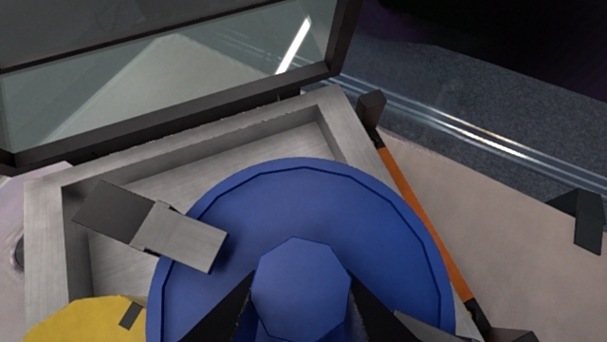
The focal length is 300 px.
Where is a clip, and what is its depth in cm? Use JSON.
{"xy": [117, 203], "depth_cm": 7.7}
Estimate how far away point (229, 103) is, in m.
0.194
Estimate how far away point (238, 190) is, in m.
0.081
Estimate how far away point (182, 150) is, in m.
0.202
